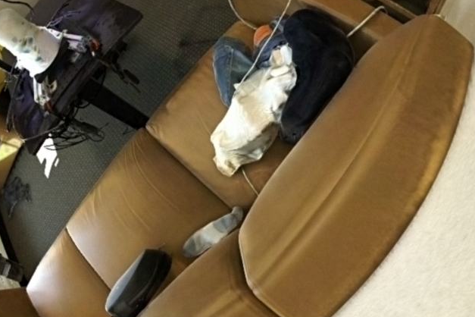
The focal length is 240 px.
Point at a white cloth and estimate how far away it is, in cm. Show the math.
Location: (251, 129)
Endpoints: (234, 96), (279, 122)
Apparent span = √((279 − 234)² + (122 − 96)²) = 52 px
Physical span ≈ 14.8 cm
Distance from the camera = focal length × physical span ÷ apparent span = 240 × 14.8 ÷ 52 = 68.3 cm
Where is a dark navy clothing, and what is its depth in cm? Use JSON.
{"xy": [317, 72], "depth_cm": 51.4}
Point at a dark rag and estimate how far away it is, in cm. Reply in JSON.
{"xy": [24, 196], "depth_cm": 164.7}
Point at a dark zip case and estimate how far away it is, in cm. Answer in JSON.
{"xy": [135, 282], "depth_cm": 53.4}
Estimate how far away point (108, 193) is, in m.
0.831
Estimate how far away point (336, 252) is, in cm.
25.3
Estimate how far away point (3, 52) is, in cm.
106.4
